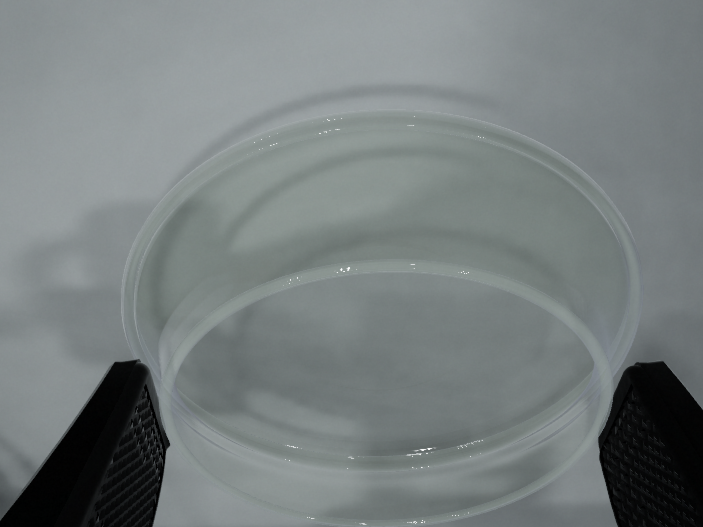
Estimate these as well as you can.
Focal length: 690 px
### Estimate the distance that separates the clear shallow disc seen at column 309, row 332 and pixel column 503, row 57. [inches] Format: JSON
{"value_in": 2.3}

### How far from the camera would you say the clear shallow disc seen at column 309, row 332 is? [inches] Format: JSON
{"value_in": 5.0}

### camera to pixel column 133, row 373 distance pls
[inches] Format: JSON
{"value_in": 4.0}

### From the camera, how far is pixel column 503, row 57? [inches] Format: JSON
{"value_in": 3.8}

